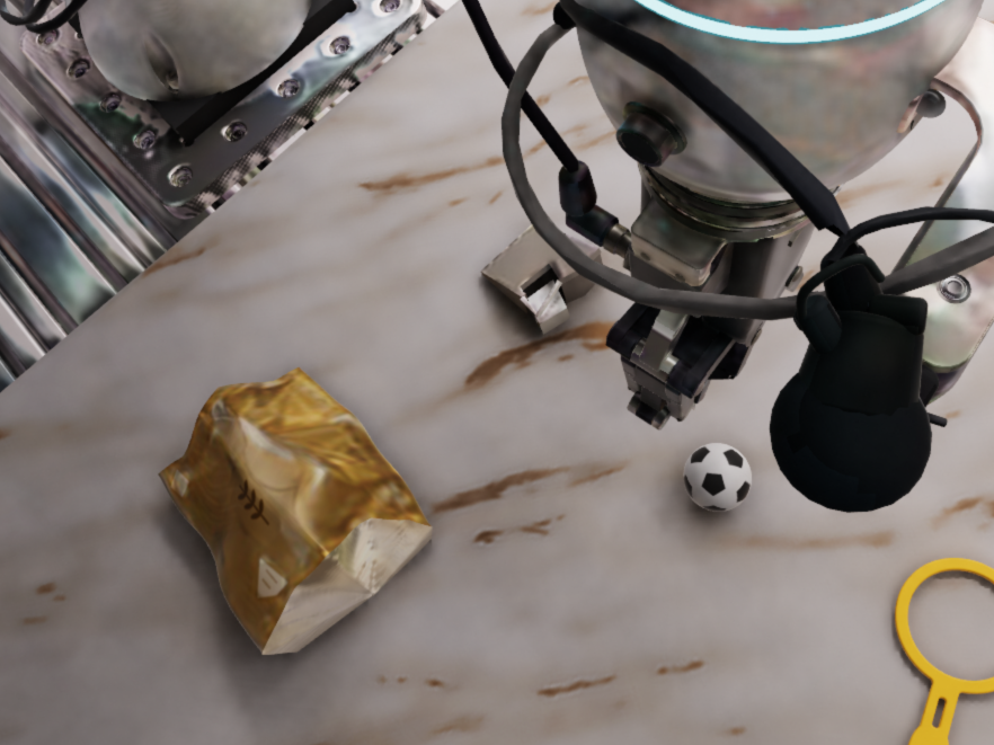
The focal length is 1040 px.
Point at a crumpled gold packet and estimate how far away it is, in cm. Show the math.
Location: (330, 516)
Opposite edges: (208, 400), (360, 604)
Size in pixels = sqrt((360 - 208)**2 + (604 - 400)**2) = 254 px
Real size ~ 13.5 cm
Depth = focal length * real size / size in pixels = 1040 * 13.5 / 254 = 55.3 cm
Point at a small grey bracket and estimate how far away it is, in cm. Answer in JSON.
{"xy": [534, 257], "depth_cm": 60.1}
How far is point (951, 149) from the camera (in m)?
0.607
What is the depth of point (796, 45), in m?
0.205
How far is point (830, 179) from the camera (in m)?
0.260
